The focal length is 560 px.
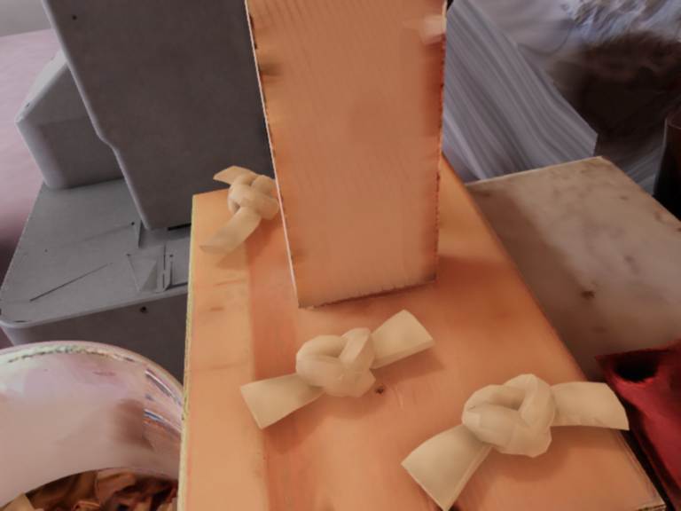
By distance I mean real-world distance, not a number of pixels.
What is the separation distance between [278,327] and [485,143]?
88.9 centimetres

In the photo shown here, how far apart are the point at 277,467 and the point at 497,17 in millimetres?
763

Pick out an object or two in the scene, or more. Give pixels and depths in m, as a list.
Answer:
- loose tan knot (246, 183): 0.277 m

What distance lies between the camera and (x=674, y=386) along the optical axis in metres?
0.211

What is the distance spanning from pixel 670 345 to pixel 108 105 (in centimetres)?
54.1

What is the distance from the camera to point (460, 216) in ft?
0.886

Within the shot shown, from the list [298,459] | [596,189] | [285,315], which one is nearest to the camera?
[298,459]

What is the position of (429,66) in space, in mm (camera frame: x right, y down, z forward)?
(28, -60, 178)

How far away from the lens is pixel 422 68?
0.178 meters

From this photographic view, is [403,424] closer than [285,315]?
Yes

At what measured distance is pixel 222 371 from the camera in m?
0.212

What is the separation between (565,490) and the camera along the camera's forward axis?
0.166m

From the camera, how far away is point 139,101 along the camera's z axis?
0.577m

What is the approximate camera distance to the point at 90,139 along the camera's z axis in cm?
76.0

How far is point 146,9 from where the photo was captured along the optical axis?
20.69 inches

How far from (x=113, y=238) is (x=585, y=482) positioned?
64.2cm

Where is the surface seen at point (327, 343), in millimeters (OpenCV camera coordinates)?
(-4, 30, 191)

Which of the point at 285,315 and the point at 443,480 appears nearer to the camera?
the point at 443,480
